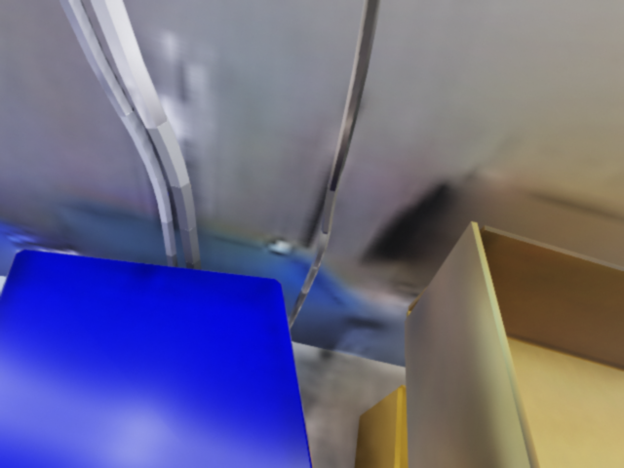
Q1. delta depth pixel <360, 131> vs the brown cardboard box at pixel <481, 414>? (in inches)
A1. 2.9 in

Q2. please estimate depth for pixel <581, 391>
(in inches)
A2. 9.3 in

Q3. What is the depth value of pixel <449, 419>? (in inches)
A3. 6.0 in

Q4. What distance separates pixel <290, 416> from the camera? (in inches)
A4. 8.7 in

Q5. Work out whether pixel <58, 170> or pixel <551, 58> is the more distant one.
A5. pixel <58, 170>

Q6. distance from camera to pixel <382, 140>? (in inches)
A6. 8.2 in

Q7. Next, the distance between pixel <360, 131> and the brown cardboard box at pixel <481, 414>. (in inches)
A7. 5.7 in

